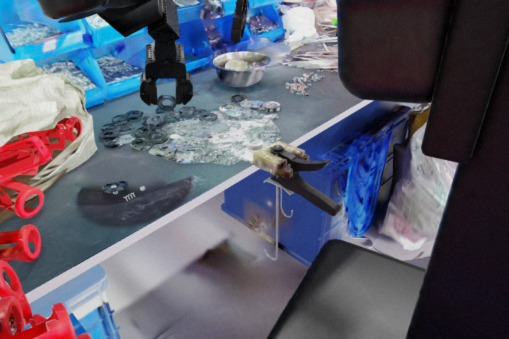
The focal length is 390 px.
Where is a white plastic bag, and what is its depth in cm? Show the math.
Location: (301, 27)
Edges: (283, 27), (314, 25)
Apparent size = √((314 − 283)² + (27 − 25)²) = 31 px
Actual size ≈ 12.1 cm
Distance from the camera = focal length × actual size ÷ apparent size = 390 × 12.1 ÷ 31 = 152.2 cm
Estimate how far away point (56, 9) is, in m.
0.396
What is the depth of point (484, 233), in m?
0.456
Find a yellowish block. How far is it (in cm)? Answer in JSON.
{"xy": [250, 156], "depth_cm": 81.8}
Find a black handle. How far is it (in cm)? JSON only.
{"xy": [330, 206], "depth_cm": 73.2}
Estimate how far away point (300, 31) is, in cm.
150.1
